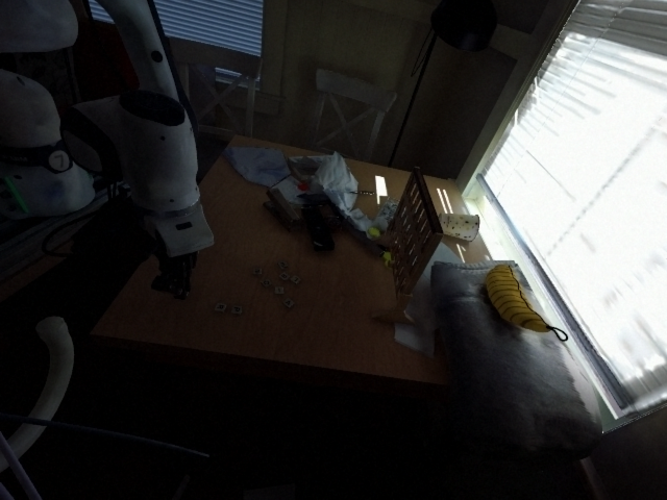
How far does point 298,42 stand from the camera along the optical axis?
160.0 cm

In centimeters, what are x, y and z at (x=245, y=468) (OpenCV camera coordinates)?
(-29.5, 73.2, 105.0)

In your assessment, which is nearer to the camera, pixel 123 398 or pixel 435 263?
pixel 435 263

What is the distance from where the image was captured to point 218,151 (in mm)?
1592

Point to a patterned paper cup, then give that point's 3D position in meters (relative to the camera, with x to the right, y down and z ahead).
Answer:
[452,228], at (0.361, -0.065, 0.946)

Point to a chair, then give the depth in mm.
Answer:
(249,64), 1517 mm

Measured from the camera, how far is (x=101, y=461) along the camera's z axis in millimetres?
987

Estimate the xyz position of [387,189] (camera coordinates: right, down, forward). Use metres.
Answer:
(0.195, -0.221, 1.135)

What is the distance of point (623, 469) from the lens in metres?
0.531

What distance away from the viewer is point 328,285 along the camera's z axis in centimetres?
72.8

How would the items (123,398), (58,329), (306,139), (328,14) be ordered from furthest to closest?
(306,139) > (328,14) > (123,398) > (58,329)

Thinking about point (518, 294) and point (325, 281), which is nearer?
point (518, 294)

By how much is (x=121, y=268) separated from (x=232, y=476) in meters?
0.757

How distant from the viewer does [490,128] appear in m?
1.160

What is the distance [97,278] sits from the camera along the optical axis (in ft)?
2.571

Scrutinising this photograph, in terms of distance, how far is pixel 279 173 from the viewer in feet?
3.459

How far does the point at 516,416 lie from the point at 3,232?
988 millimetres

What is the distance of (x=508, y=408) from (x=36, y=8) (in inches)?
38.40

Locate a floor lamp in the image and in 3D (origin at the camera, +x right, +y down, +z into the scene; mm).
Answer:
(454,19), at (354, -673, 913)

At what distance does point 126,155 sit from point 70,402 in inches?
45.82
